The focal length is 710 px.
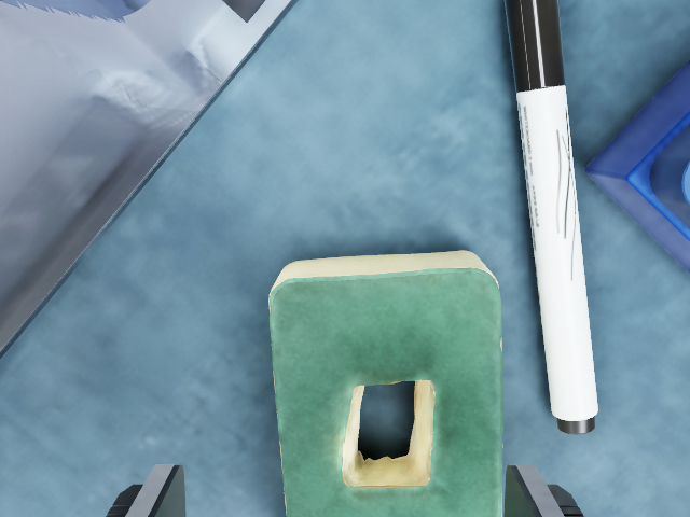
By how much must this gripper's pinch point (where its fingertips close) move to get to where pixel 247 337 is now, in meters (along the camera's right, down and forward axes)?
(-0.034, -0.035, 0.056)

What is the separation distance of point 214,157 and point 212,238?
28mm

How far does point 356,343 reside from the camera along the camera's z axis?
21.8 cm

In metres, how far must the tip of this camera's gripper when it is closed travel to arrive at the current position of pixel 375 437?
0.063

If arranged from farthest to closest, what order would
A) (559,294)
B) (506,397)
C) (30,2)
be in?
1. (30,2)
2. (506,397)
3. (559,294)

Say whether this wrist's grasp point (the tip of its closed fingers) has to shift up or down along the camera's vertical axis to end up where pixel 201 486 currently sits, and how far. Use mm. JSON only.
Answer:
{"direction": "down", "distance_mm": 21}

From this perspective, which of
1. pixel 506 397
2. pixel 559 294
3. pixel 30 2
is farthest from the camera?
pixel 30 2

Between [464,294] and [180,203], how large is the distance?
0.331 ft

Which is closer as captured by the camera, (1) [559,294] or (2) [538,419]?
(1) [559,294]

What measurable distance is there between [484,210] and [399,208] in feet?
0.095

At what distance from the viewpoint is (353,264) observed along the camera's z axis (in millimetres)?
232

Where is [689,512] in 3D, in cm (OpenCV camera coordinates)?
(12.6, 9.3, 26.0)

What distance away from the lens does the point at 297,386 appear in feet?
0.716

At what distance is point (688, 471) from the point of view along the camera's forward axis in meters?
0.258

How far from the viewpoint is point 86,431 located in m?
0.259

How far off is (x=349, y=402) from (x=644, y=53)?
147mm

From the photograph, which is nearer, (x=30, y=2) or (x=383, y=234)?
(x=383, y=234)

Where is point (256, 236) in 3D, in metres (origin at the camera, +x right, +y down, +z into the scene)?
(-0.031, -0.008, 0.245)

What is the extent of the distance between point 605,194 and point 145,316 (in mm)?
164

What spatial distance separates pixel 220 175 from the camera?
242mm

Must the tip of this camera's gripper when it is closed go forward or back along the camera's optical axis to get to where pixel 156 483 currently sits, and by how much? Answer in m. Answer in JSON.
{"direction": "back", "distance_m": 0.021}

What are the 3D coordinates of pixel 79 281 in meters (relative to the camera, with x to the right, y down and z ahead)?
(-0.093, 0.008, 0.249)

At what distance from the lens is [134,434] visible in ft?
0.851

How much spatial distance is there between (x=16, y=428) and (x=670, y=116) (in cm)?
24.3

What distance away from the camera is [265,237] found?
0.805ft

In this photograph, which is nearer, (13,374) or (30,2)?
(13,374)

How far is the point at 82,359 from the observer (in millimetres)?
255
